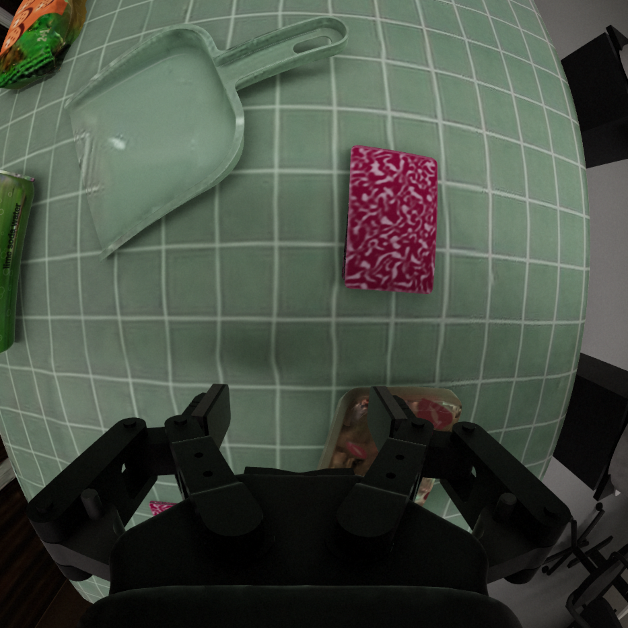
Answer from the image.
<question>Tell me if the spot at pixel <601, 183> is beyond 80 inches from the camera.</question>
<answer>No.</answer>
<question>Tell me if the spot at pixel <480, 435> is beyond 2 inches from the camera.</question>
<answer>Yes.</answer>
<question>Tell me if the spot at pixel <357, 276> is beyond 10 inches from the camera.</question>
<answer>No.</answer>
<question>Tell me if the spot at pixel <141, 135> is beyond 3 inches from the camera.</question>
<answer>Yes.</answer>
